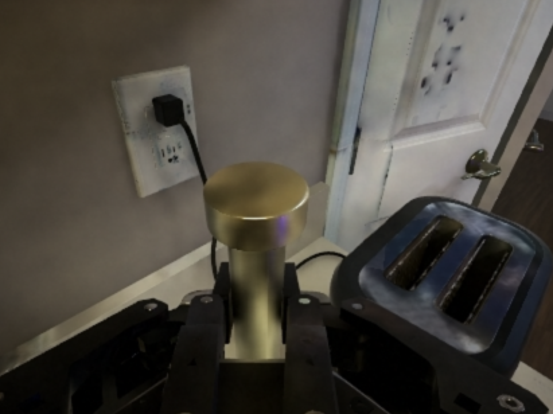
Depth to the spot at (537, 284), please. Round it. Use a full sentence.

In camera coordinates, the spot at (537, 284) has a depth of 0.31 metres.

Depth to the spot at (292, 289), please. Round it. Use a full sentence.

In camera coordinates, the spot at (292, 289) has a depth of 0.14 metres.

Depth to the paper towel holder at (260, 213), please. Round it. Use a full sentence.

In camera coordinates, the paper towel holder at (260, 213) has a depth of 0.10 metres.

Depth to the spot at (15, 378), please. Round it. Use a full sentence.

In camera coordinates, the spot at (15, 378) has a depth of 0.08 metres.

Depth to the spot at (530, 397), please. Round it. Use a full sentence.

In camera coordinates, the spot at (530, 397) has a depth of 0.08 metres.

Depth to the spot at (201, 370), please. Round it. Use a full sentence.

In camera coordinates, the spot at (201, 370) has a depth of 0.08 metres.

